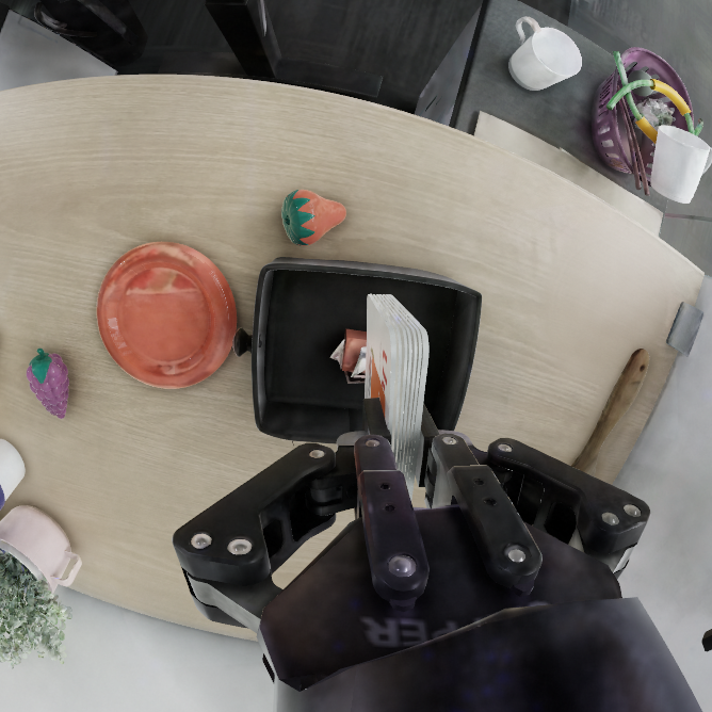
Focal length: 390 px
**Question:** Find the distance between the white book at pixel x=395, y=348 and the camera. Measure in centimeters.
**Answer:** 12.9 centimetres

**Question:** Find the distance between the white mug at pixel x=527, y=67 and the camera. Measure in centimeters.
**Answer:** 37.1 centimetres

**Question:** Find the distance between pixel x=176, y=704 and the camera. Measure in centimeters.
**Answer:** 36.7 centimetres

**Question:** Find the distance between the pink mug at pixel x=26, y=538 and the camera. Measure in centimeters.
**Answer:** 33.4 centimetres

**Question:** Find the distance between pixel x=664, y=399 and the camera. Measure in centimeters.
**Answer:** 39.6 centimetres

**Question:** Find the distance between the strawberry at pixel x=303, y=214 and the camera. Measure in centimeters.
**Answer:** 27.2 centimetres

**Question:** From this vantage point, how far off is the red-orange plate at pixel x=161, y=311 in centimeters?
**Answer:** 32.8 centimetres

